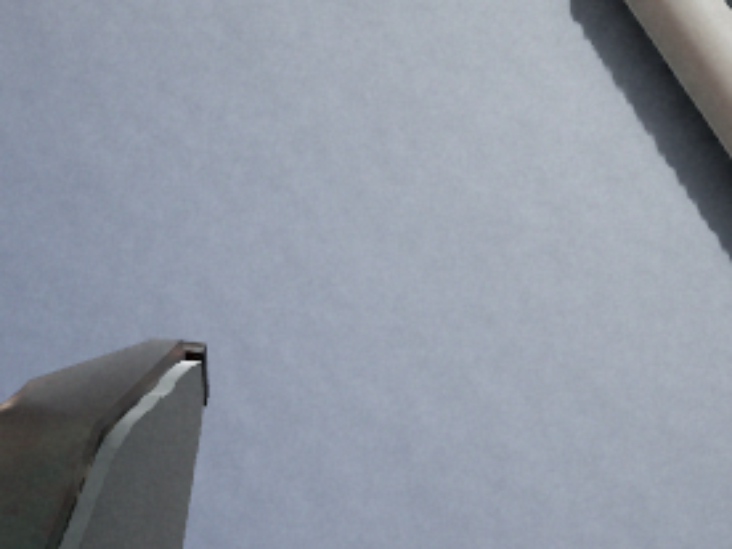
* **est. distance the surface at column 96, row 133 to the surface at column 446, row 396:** 92 millimeters.
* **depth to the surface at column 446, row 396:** 242 millimeters.
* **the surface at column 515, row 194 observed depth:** 263 millimeters.
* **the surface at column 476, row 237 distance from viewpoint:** 259 millimeters.
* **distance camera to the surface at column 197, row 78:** 283 millimeters.
